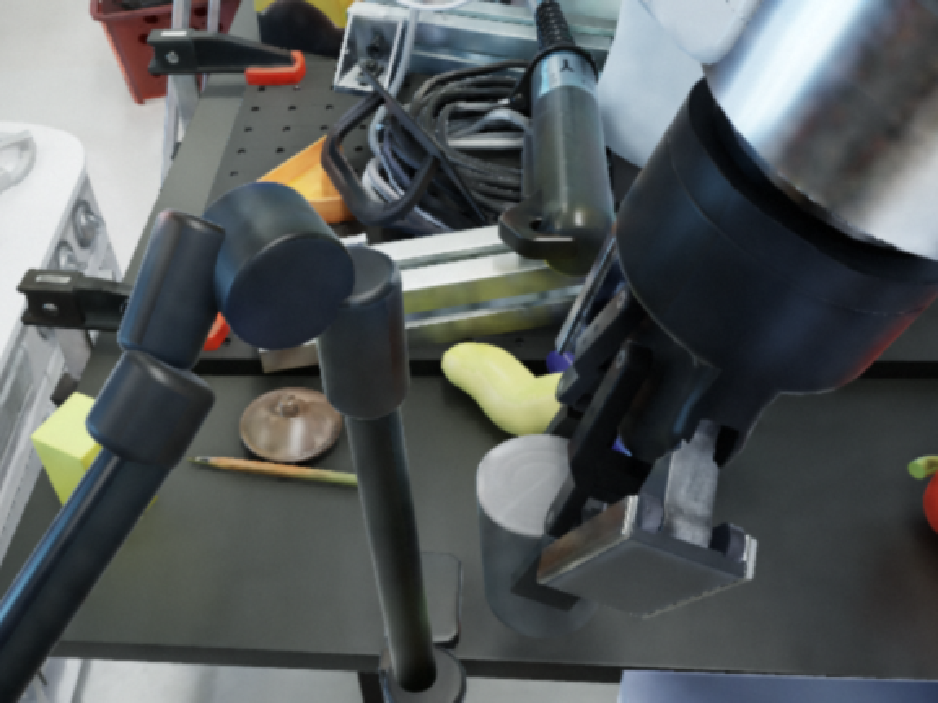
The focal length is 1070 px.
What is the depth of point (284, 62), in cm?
74.5
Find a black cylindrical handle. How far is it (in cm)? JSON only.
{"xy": [570, 244], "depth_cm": 48.2}
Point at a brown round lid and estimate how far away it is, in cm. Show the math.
Position in the image: (264, 423)
Opposite edges: (239, 424), (341, 424)
Size in pixels = 341 - 239 = 102 px
Actual size ~ 5.0 cm
Depth = focal length * actual size / size in pixels = 1070 * 5.0 / 102 = 52.5 cm
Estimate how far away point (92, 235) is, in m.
1.213
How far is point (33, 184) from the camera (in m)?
1.188
